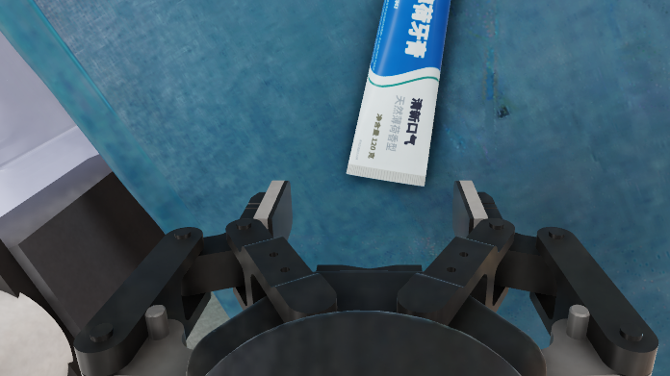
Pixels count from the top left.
**What's farther from the viewpoint: the toothpaste tube at [400, 133] or point [123, 291]?**
The toothpaste tube at [400, 133], I'd say.

**how far away is point [560, 81] from the camera in this shot**
34.9 cm.

**Nearer to camera: point [124, 333], or point [188, 143]?**
I'd say point [124, 333].

**Find the distance between point [119, 73] and the camera.**
Roughly 37.6 cm from the viewpoint.

**Is point [244, 118] at less than 90 cm from the camera?**
Yes

